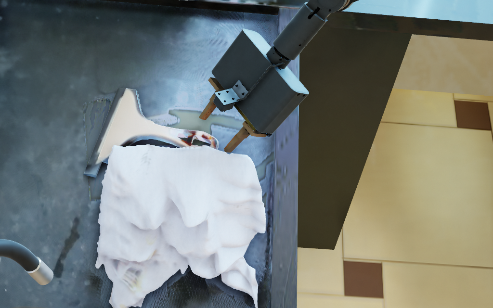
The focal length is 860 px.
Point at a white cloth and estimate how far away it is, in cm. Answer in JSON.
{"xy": [213, 196], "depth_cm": 126.9}
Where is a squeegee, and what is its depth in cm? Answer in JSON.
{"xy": [121, 117], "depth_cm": 138.2}
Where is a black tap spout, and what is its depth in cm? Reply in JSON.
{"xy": [36, 265], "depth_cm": 108.4}
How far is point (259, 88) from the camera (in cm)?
130.4
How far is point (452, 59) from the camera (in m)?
2.504
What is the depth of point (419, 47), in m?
2.465
